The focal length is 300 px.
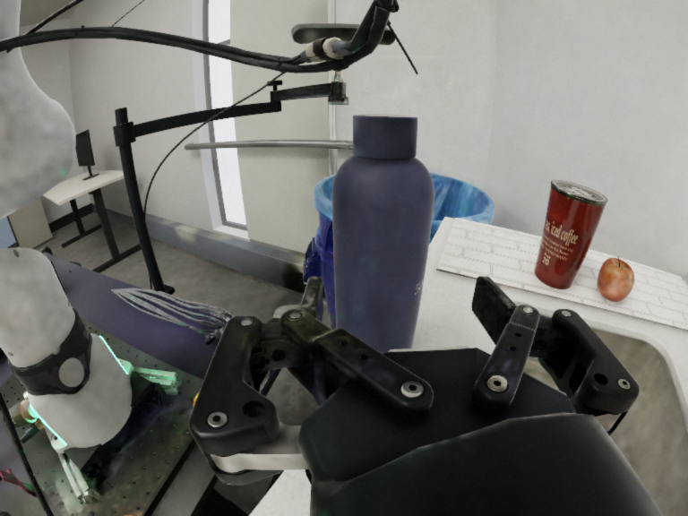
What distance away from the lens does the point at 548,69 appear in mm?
637

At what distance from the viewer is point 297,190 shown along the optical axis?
151.5 centimetres

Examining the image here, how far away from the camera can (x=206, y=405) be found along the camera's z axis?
0.221 ft

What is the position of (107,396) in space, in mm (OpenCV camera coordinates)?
(-290, 170, 262)

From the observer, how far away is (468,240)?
499 millimetres

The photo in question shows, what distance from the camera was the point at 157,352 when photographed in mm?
440

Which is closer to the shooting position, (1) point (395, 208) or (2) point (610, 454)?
(2) point (610, 454)

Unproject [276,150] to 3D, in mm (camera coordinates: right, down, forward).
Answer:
(-349, -557, 1462)

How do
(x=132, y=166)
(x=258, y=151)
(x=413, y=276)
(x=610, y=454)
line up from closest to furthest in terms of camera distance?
(x=610, y=454), (x=413, y=276), (x=132, y=166), (x=258, y=151)

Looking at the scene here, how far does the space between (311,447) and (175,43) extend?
0.785 feet

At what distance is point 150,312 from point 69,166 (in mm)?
400

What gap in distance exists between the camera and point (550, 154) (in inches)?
28.95

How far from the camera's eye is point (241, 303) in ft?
5.746

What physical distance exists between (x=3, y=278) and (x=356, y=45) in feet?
1.081

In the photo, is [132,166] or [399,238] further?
[132,166]

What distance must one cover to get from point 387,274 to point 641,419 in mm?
473

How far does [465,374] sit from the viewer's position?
84mm
